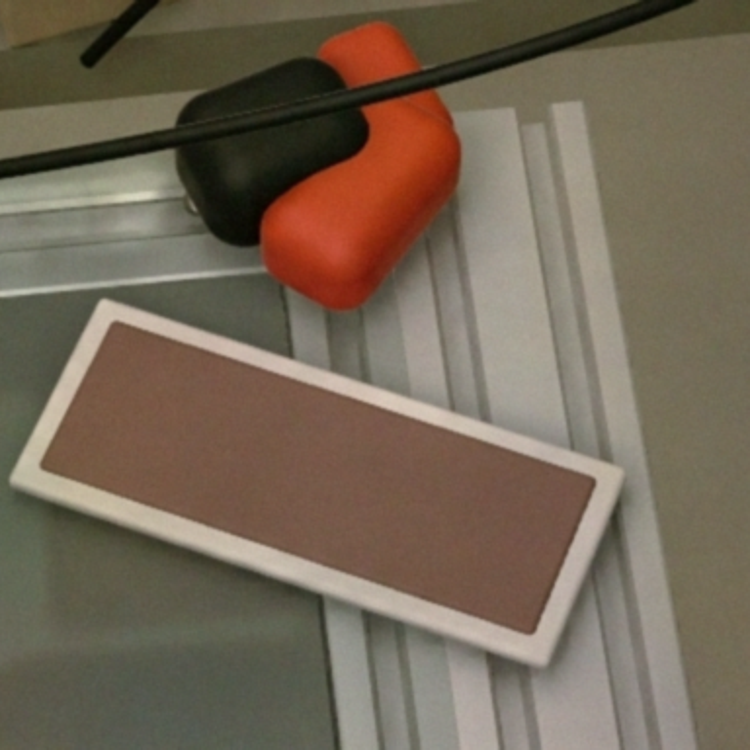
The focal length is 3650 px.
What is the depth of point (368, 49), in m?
1.00
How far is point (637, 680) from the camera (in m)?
0.94
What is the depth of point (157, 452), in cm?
95.5
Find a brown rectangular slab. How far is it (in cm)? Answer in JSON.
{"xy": [489, 510], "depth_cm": 94.2}
